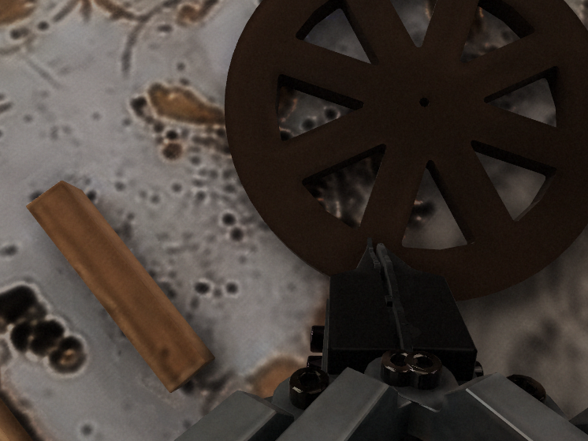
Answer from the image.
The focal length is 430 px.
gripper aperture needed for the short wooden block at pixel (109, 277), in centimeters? about 1.6cm
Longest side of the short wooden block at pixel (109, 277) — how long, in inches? about 2.8in
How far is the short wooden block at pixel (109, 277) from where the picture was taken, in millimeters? about 123mm
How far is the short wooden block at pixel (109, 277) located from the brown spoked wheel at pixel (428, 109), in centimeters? about 11.0cm
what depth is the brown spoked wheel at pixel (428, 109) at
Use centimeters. about 14.1cm
